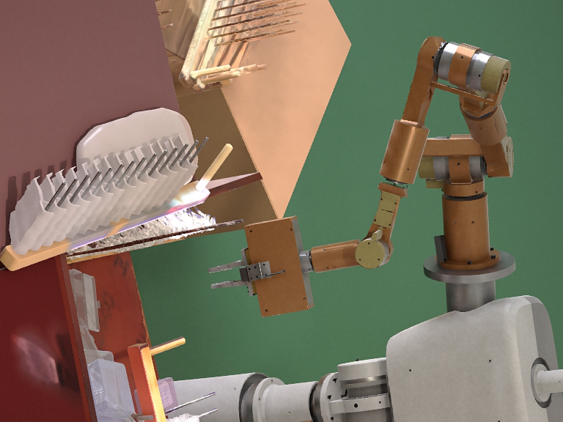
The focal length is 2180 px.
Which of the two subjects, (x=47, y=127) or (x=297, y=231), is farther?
(x=297, y=231)

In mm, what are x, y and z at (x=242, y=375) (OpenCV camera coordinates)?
(-76, 318, 4210)

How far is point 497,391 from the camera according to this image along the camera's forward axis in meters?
3.85

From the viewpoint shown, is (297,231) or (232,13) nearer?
(297,231)

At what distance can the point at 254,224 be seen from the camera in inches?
143.13

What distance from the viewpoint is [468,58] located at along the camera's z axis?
347.8cm

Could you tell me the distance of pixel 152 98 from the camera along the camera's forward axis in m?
3.34

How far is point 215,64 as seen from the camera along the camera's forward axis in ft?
15.06

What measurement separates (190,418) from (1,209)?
689 mm

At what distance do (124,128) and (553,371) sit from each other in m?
1.06

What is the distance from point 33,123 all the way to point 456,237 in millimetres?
1069

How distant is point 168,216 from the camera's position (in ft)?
12.27

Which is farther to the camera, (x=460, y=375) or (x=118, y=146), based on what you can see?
(x=460, y=375)

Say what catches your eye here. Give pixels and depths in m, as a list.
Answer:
- wooden rack (119, 245): 3.474 m
- wooden racks (187, 80): 4.494 m

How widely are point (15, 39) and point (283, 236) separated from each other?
727 mm

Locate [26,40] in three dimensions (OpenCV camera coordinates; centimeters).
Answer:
(-36.2, -24.1, 309.2)

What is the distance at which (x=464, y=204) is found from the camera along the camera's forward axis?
3877mm

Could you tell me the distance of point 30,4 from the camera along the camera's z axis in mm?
3113
